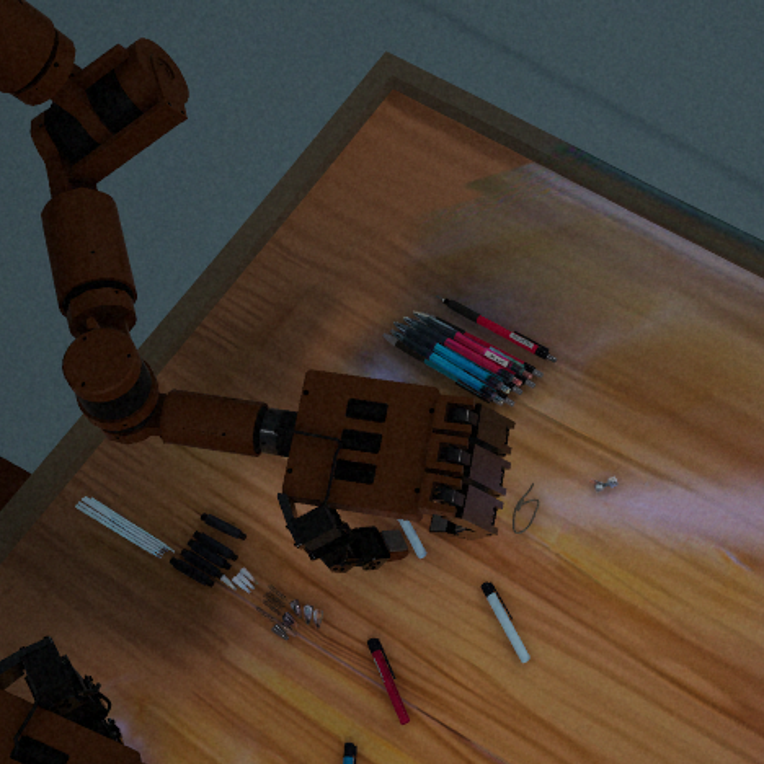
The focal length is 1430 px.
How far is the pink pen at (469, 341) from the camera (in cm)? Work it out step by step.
Physical size ~ 12.5 cm
Opposite edges: (426, 318), (532, 375)
Apparent size = sqrt((532 - 426)**2 + (375 - 318)**2) = 120 px
Depth = focal length * physical size / apparent size = 1430 * 12.5 / 120 = 149.0 cm
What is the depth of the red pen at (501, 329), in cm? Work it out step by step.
Physical size ~ 14.6 cm
Opposite edges: (437, 295), (556, 359)
Apparent size = sqrt((556 - 437)**2 + (359 - 295)**2) = 135 px
Depth = focal length * physical size / apparent size = 1430 * 14.6 / 135 = 154.7 cm
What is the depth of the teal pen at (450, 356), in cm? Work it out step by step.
Physical size ~ 12.5 cm
Opposite edges: (406, 330), (509, 392)
Apparent size = sqrt((509 - 406)**2 + (392 - 330)**2) = 120 px
Depth = focal length * physical size / apparent size = 1430 * 12.5 / 120 = 149.0 cm
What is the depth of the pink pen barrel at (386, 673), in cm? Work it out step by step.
Physical size ~ 8.5 cm
Opposite edges: (372, 638), (407, 722)
Apparent size = sqrt((407 - 372)**2 + (722 - 638)**2) = 91 px
Depth = focal length * physical size / apparent size = 1430 * 8.5 / 91 = 133.6 cm
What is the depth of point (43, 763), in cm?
96.6
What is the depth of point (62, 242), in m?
1.323
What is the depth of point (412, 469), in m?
1.250
